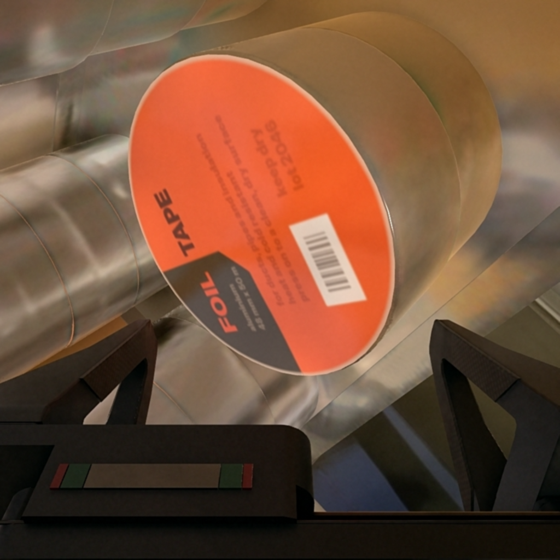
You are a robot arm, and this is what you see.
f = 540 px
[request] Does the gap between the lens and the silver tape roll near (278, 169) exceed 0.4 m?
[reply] No.
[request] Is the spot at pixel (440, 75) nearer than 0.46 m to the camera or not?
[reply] Yes.
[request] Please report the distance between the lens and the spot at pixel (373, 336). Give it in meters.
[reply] Its depth is about 0.186 m.
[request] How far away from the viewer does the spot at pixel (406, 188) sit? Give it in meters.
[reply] 0.168 m.
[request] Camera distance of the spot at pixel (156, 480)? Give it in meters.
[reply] It's roughly 0.090 m from the lens.
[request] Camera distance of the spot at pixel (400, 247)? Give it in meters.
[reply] I'd estimate 0.166 m.
